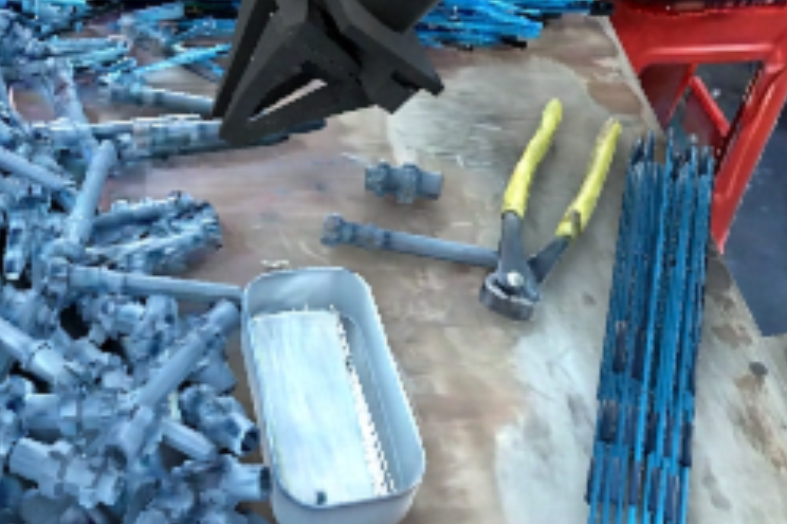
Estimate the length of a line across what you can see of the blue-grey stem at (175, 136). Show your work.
Physical span ≈ 4.4 cm
Opposite edges: (130, 136), (218, 136)
Apparent span = 218 - 130 = 88 px
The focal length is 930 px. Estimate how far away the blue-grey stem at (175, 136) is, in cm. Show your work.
Distance from the camera = focal length · physical span / apparent span = 930 · 4.4 / 88 = 46.5 cm
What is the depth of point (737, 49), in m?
1.205
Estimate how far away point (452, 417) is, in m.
0.440
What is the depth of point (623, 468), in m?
0.417
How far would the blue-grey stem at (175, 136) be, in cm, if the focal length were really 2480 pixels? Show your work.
Distance from the camera = focal length · physical span / apparent span = 2480 · 4.4 / 88 = 124.0 cm
